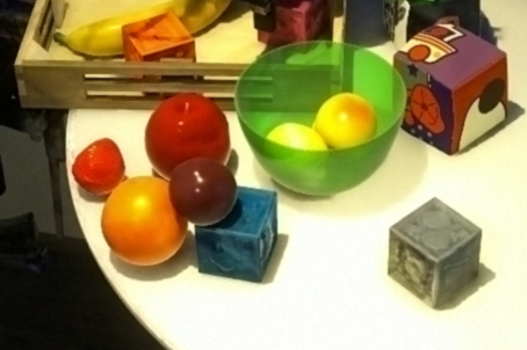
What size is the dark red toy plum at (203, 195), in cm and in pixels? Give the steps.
Physical size ≈ 5.4 cm
Opposite edges: (203, 157), (203, 225)
Size in the image = 225 - 157 = 68 px
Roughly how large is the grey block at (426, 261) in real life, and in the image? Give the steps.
Physical size ≈ 7.6 cm
Opposite edges: (406, 288), (461, 214)
Size in the image = sqrt((461 - 406)^2 + (288 - 214)^2) = 92 px
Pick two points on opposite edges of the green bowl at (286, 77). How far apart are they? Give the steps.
Physical size ≈ 14.9 cm
Opposite edges: (234, 95), (396, 136)
Size in the image = sqrt((396 - 234)^2 + (136 - 95)^2) = 167 px
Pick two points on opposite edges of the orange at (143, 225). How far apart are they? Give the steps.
Physical size ≈ 7.2 cm
Opposite edges: (122, 182), (162, 261)
Size in the image = sqrt((162 - 122)^2 + (261 - 182)^2) = 89 px
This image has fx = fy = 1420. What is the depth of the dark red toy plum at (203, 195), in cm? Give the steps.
Depth = focal length * physical size / size in the image = 1420 * 5.4 / 68 = 112.8 cm
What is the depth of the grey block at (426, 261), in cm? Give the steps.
Depth = focal length * physical size / size in the image = 1420 * 7.6 / 92 = 117.3 cm
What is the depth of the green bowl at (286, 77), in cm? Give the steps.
Depth = focal length * physical size / size in the image = 1420 * 14.9 / 167 = 126.7 cm
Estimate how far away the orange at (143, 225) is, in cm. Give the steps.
Depth = focal length * physical size / size in the image = 1420 * 7.2 / 89 = 114.9 cm
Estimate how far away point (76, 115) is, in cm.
133.0
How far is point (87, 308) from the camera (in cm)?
258.4
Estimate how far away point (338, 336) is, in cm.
112.0
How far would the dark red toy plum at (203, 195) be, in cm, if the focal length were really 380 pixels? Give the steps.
Depth = focal length * physical size / size in the image = 380 * 5.4 / 68 = 30.2 cm
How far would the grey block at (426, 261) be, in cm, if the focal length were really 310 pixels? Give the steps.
Depth = focal length * physical size / size in the image = 310 * 7.6 / 92 = 25.6 cm
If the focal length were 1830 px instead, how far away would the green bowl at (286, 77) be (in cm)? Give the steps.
Depth = focal length * physical size / size in the image = 1830 * 14.9 / 167 = 163.3 cm
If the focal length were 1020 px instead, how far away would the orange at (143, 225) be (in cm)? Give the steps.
Depth = focal length * physical size / size in the image = 1020 * 7.2 / 89 = 82.5 cm
